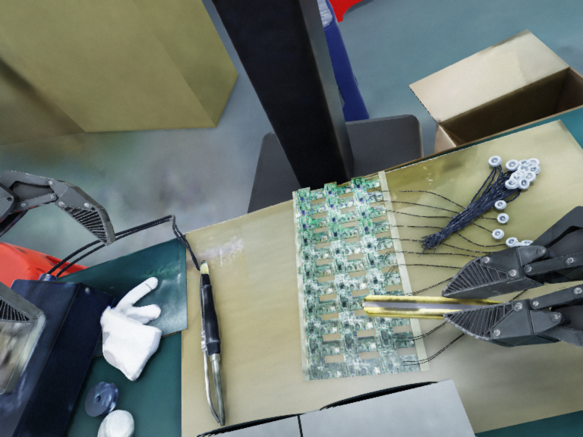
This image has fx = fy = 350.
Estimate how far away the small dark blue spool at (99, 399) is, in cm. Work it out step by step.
Real span ~ 4.2 cm
Endpoints: (85, 399), (118, 399)
Apparent span = 118 - 85 = 33 px
Depth = focal length * real span / apparent span = 350 * 4.2 / 33 = 44.5 cm
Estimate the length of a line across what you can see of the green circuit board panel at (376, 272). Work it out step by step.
Real span ~ 26.3 cm
Endpoints: (368, 178), (385, 373)
Apparent span = sqrt((385 - 368)**2 + (373 - 178)**2) = 196 px
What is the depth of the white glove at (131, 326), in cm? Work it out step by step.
Real span ~ 12.9 cm
Endpoints: (130, 291), (133, 380)
Apparent span = sqrt((133 - 130)**2 + (380 - 291)**2) = 89 px
Depth = focal length * real span / apparent span = 350 * 12.9 / 89 = 50.7 cm
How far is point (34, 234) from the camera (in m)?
1.870
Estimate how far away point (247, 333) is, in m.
0.464
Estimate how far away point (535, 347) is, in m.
0.365
